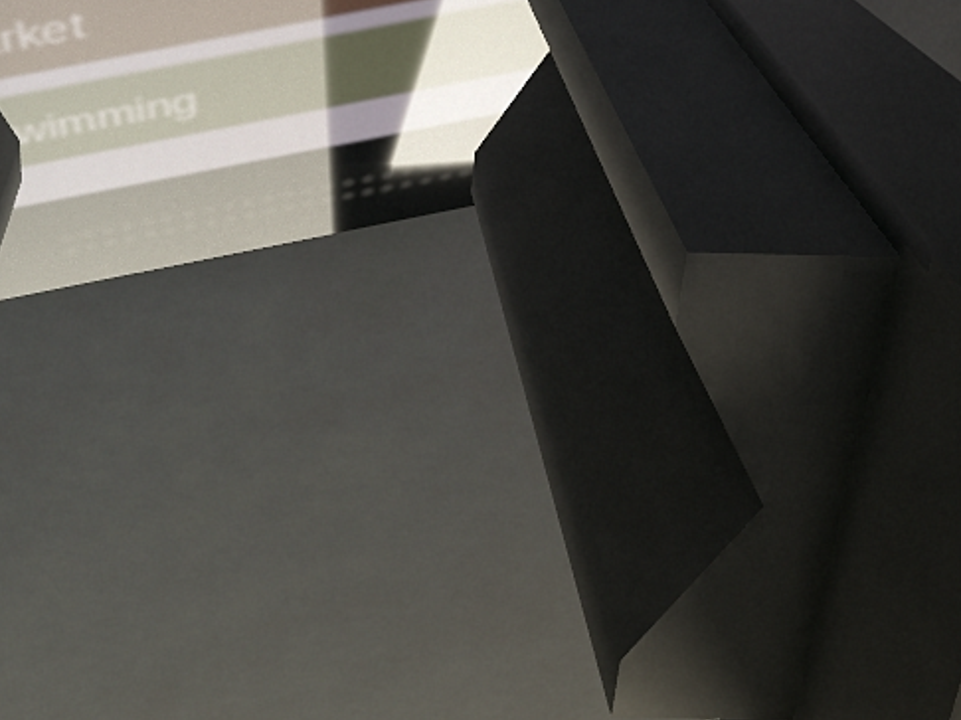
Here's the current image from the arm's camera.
In this image, is the surface at (234,26) less than 4.5 centimeters from the tips of the fingers?
no
how far left right up down to get on the surface at (208,455)
Use cm. A rough figure will do. Use a full sentence.
To center the surface at (208,455) on the tool axis, the gripper moves 1 centimeter to the left and 11 centimeters down.
How far must I push the gripper forward so the fingertips line up with the surface at (208,455)? Use cm. A rough figure will do. Use a full sentence.
Along the tool axis, the surface at (208,455) sits beyond the tool tip by 13 centimeters.
